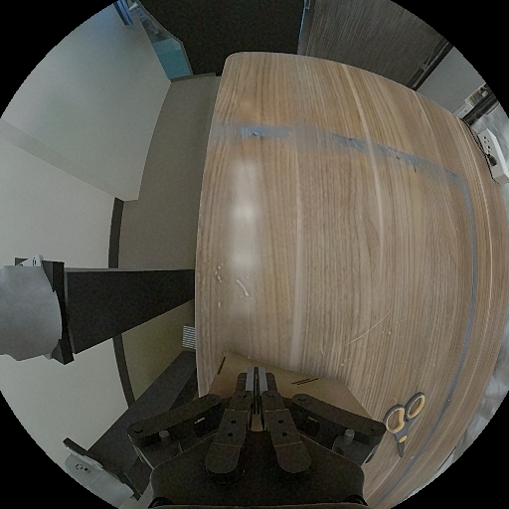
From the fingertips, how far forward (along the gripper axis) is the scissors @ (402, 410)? 5.3 cm
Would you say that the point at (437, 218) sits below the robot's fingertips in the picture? no
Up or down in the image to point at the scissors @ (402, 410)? down
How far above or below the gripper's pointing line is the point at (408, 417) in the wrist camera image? down 16.4 cm
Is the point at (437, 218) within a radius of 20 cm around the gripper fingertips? no
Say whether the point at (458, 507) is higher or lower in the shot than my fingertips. lower
